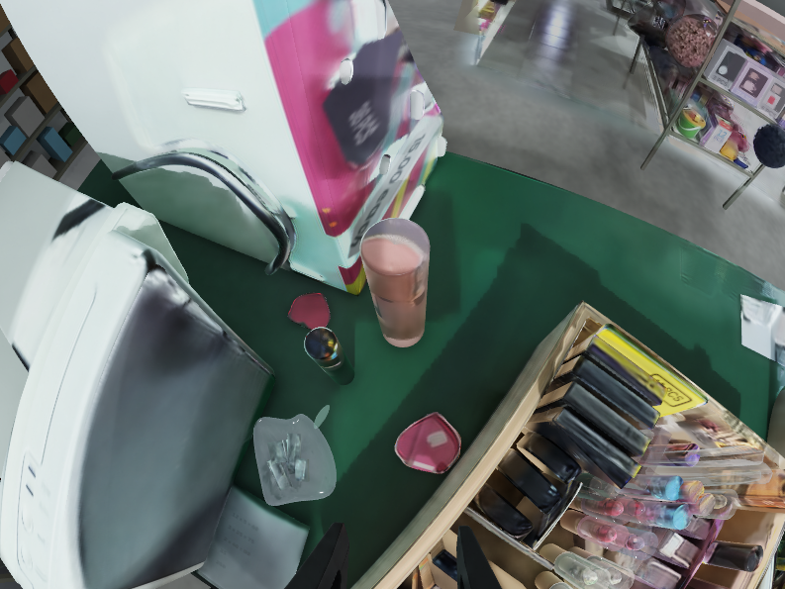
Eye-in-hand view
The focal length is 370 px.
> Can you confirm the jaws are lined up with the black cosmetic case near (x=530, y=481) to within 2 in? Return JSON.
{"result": false}
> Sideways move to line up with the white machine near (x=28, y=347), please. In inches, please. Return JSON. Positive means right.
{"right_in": -7.7}
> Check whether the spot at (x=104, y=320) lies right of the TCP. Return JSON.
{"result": false}
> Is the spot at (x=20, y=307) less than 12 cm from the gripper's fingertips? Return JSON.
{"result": false}
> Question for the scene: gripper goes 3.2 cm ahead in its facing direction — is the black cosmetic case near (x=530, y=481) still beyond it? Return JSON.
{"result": true}
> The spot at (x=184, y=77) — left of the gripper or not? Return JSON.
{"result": true}
